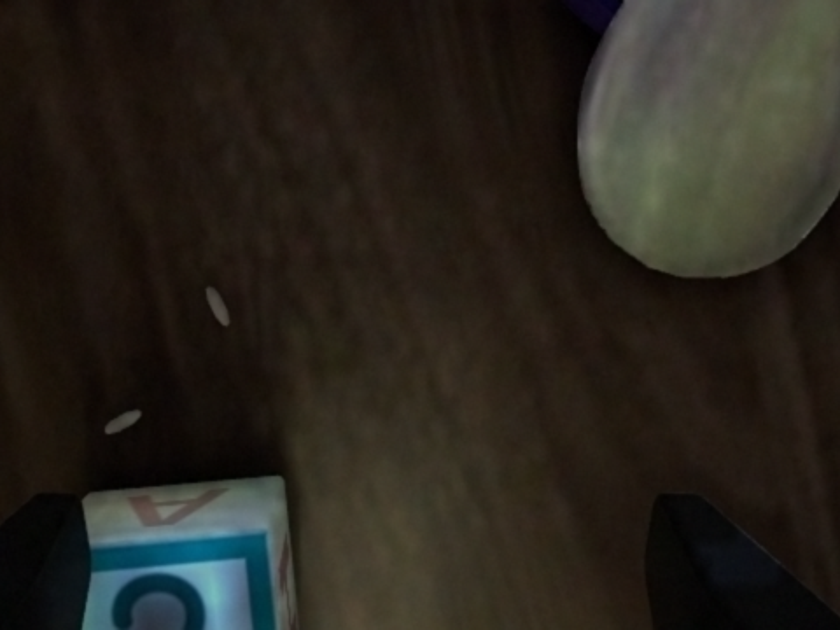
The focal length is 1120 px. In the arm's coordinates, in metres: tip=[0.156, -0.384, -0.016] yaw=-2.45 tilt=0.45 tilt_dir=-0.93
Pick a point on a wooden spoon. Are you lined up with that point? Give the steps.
Wooden spoon: pixel (716, 125)
Spot straight below the gripper: (360, 427)
Gap right in the picture ≈ 0.047 m
Gap up in the picture ≈ 0.044 m
Picture right, in the arm's axes = (cos(yaw), sin(yaw)) = (cos(-2.45), sin(-2.45)) = (-0.770, -0.638)
Picture up, in the arm's axes = (-sin(yaw), cos(yaw)) = (0.638, -0.770)
Move = gap right · picture right + gap up · picture up = 0.047 · (-0.770, -0.638) + 0.044 · (0.638, -0.770) = (-0.008, -0.064) m
New position = tip + move = (0.156, -0.384) + (-0.008, -0.064) = (0.148, -0.448) m
Length of the move = √((-0.008)² + (-0.064)²) = 0.064 m
Lined up (within 0.02 m)? 0.064 ≥ 0.02, so no
